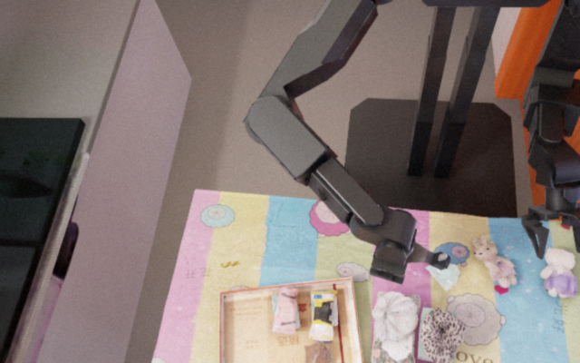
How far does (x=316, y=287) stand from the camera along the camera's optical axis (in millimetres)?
1146

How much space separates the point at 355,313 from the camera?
1076 millimetres

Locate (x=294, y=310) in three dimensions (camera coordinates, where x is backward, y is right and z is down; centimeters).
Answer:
(-109.2, 1.1, 28.2)

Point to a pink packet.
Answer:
[284,302]

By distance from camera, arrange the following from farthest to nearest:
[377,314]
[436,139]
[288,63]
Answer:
[436,139]
[377,314]
[288,63]

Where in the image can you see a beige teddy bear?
[500,268]

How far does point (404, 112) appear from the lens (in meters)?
1.956

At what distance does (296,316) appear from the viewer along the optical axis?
1.099 m

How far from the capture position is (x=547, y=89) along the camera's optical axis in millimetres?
1133

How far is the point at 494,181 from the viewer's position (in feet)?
5.827

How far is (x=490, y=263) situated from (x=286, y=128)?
554mm

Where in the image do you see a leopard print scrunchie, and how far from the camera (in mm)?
(444, 341), 980 mm

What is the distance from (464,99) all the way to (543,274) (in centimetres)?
54.1

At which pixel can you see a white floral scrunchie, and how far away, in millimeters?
(392, 329), 1001 millimeters

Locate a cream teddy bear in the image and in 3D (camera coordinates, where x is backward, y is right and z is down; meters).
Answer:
[563,288], at (-1.044, 0.571, 0.223)

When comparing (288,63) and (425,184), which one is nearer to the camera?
(288,63)

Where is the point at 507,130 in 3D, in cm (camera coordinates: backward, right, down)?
(-186.5, 81.3, -19.1)

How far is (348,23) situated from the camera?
3.036 ft

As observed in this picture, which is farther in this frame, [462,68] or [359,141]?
[359,141]

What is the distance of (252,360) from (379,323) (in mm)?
292

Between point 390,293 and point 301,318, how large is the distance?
0.701 feet

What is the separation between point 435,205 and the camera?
176.3 centimetres
